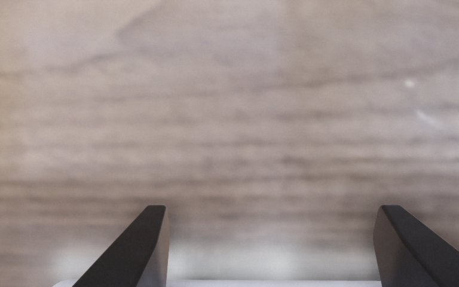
Query: Looking down the gripper's axis, how far ahead of the tips is the point at (198, 229) (cm)?
Result: About 1.2 cm
Query: Looking down the gripper's axis, how far ahead of the tips is the point at (440, 21) (cm)?
Result: About 4.1 cm
Query: Looking down the gripper's axis, how far ahead of the tips is the point at (157, 143) (cm)?
Result: About 2.4 cm
Query: The point at (198, 229) - right of the hand or not?
Result: No
Query: Could you tell me how far to the left or right the point at (157, 143) is from the fingers (cm)?
Result: Left: 2.8 cm
Query: Looking at the image, is the point at (440, 21) situated on the gripper's left or right?
Result: Right
